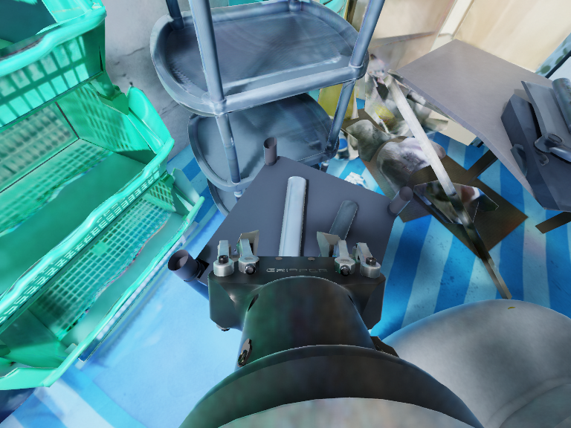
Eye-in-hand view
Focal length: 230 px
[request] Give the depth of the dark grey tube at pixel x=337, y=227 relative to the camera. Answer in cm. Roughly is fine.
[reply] 37
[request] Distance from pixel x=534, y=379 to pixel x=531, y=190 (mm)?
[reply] 340
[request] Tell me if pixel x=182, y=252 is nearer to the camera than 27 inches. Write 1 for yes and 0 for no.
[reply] 1
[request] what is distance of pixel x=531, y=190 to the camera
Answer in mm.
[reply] 463
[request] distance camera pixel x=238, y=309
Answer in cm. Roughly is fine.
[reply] 11
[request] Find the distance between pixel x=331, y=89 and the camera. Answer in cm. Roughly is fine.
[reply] 111
